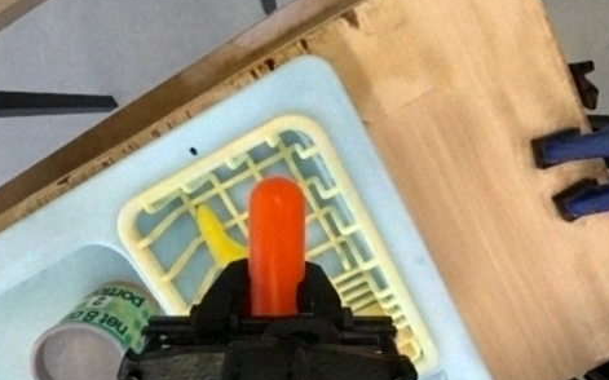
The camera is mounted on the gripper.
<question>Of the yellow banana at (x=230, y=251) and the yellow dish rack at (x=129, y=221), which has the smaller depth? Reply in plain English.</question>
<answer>The yellow dish rack, by the look of it.</answer>
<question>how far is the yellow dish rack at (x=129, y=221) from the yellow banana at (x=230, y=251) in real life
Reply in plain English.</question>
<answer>Just about 65 mm.</answer>
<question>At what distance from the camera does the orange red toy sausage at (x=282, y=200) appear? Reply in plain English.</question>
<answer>150 mm, roughly.</answer>
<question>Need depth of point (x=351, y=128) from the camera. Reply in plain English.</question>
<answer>196 mm, roughly.</answer>
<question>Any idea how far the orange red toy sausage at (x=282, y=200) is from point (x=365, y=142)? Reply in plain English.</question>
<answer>72 mm</answer>
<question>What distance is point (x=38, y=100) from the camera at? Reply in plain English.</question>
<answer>I'd estimate 677 mm.</answer>
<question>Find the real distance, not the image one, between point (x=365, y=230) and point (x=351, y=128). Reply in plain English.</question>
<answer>It's about 58 mm.</answer>
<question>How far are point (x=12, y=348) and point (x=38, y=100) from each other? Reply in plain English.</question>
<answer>It comes to 572 mm.</answer>
